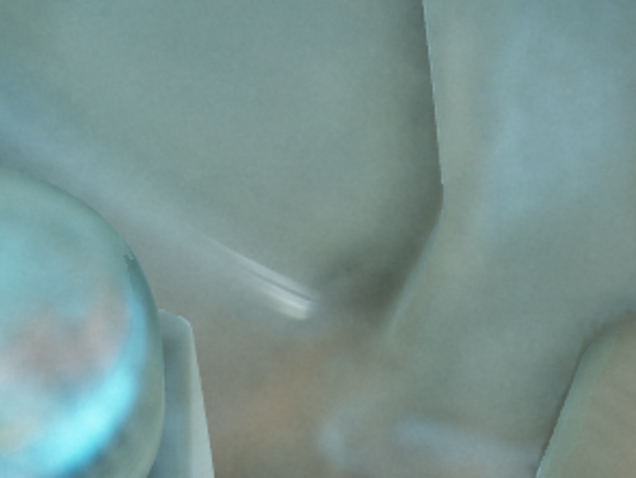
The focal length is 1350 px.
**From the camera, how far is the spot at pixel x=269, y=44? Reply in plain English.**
The camera sees the spot at pixel x=269, y=44 at a depth of 158 mm.

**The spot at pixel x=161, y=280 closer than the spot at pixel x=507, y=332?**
no

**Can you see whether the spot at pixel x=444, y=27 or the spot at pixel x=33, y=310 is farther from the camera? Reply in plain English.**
Of the spot at pixel x=444, y=27 and the spot at pixel x=33, y=310, the camera is farther from the spot at pixel x=444, y=27.

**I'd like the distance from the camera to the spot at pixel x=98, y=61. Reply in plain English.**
The estimated depth of the spot at pixel x=98, y=61 from the camera is 170 mm.

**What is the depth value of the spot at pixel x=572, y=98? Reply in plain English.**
In this image, the depth of the spot at pixel x=572, y=98 is roughly 126 mm.

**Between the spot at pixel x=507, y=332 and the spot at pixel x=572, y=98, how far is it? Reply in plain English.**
As the crow flies, the spot at pixel x=572, y=98 to the spot at pixel x=507, y=332 is 31 mm.

